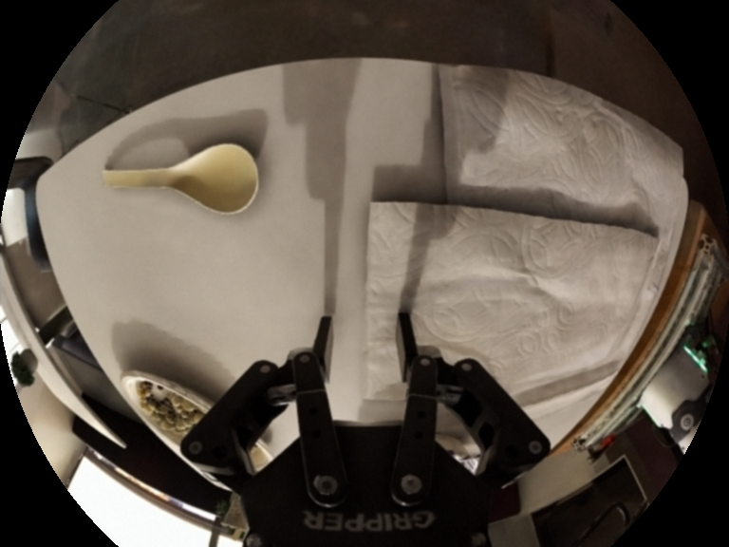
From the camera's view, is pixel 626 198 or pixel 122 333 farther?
pixel 122 333

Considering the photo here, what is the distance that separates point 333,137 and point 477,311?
13.1cm

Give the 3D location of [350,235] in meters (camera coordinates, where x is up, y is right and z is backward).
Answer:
(0.020, -0.007, -0.132)

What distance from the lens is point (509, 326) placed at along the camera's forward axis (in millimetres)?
157

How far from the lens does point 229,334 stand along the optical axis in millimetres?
164

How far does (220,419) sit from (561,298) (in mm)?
216

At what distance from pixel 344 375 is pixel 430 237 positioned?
0.394 feet

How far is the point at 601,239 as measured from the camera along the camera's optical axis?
4.83 inches

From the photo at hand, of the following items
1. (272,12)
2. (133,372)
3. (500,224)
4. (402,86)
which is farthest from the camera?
(272,12)

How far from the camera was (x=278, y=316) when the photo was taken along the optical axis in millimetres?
156

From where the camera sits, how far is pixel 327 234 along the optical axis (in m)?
0.131

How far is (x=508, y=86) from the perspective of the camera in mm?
89

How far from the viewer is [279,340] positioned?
165 mm

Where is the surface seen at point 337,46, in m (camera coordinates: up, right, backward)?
(0.747, -0.089, -0.593)

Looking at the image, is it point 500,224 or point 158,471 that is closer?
point 500,224

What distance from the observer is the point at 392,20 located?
0.543 metres

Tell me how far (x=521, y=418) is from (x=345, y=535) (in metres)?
0.075
